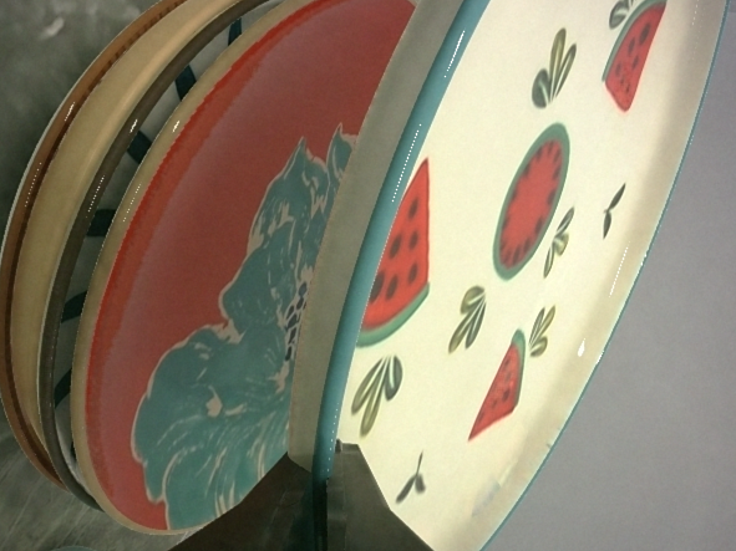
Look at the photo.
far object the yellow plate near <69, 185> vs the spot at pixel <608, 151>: the spot at pixel <608, 151>
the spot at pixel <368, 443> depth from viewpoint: 17 cm
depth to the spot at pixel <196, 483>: 30 cm
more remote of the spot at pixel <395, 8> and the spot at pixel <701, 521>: the spot at pixel <701, 521>
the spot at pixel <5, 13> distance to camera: 22 cm
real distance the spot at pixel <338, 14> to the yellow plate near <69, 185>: 11 cm
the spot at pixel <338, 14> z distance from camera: 25 cm
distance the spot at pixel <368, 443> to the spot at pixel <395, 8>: 17 cm
